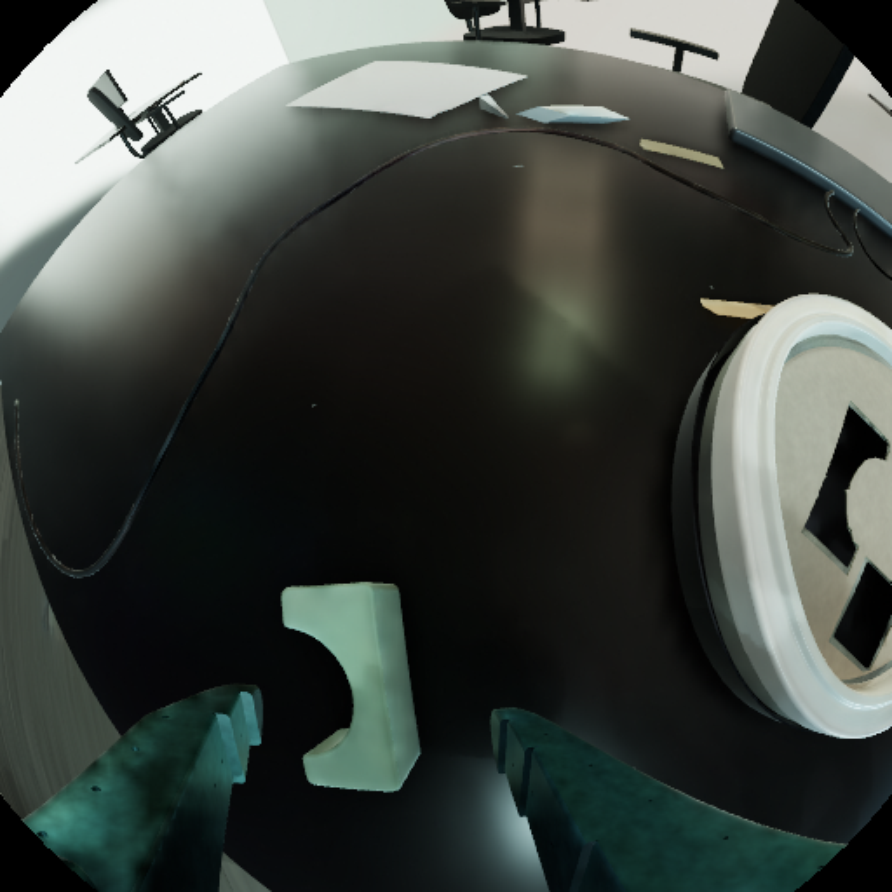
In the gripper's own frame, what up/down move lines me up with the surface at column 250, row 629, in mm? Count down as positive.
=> +11
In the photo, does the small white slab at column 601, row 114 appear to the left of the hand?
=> No
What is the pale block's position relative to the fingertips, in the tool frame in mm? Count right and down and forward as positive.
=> (-10, +19, +27)
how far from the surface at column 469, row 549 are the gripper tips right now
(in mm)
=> 69
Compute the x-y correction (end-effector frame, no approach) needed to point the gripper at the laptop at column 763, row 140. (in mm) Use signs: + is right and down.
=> (+273, -320)
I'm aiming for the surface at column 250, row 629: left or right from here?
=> left
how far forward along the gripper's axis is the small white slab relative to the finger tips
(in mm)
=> 99
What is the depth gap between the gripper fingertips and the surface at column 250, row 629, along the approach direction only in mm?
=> 67
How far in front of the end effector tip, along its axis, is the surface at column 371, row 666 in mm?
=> 31
